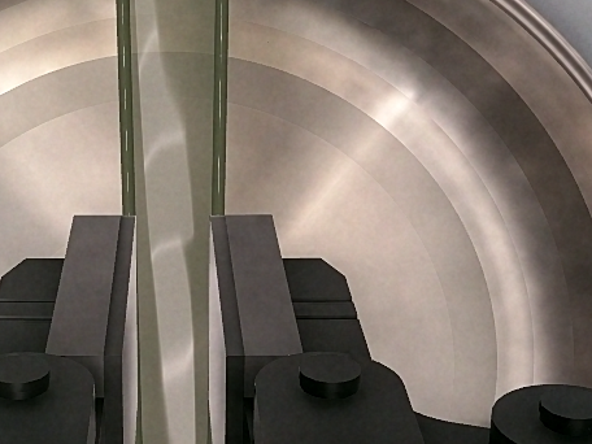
depth at pixel (571,17) ... 19.8 cm
pixel (551,235) depth value ... 20.1 cm
pixel (416,29) depth (from camera) ... 19.1 cm
